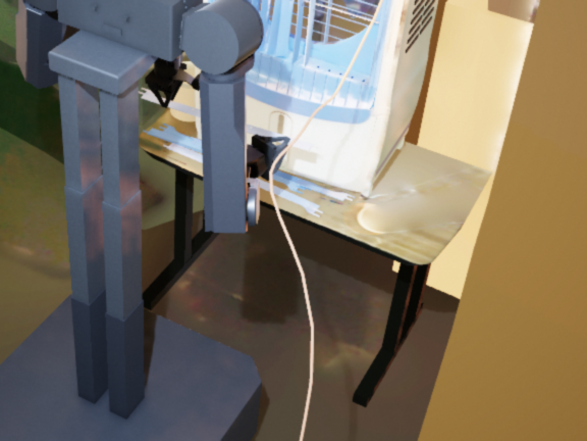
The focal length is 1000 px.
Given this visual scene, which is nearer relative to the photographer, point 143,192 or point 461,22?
point 461,22

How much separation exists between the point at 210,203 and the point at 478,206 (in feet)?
4.053

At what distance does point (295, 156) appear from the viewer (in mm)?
2609

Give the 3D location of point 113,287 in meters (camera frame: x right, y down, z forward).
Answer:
(-0.394, 0.146, 2.187)

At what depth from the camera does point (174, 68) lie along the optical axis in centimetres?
243.0

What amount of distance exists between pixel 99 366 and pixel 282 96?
804mm

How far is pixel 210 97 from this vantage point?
1861 millimetres

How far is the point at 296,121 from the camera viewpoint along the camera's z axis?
8.336 ft

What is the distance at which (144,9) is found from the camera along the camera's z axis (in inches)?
71.77

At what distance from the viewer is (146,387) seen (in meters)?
2.546

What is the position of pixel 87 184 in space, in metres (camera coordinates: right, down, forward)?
(-0.427, -0.075, 2.065)

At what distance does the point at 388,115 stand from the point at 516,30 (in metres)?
0.432

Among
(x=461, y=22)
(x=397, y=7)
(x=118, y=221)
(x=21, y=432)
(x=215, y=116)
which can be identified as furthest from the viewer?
(x=461, y=22)

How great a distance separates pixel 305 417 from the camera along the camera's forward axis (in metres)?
1.989

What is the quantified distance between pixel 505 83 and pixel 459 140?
25.1 centimetres

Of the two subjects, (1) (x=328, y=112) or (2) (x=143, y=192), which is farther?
(2) (x=143, y=192)

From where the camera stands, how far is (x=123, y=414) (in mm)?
2458
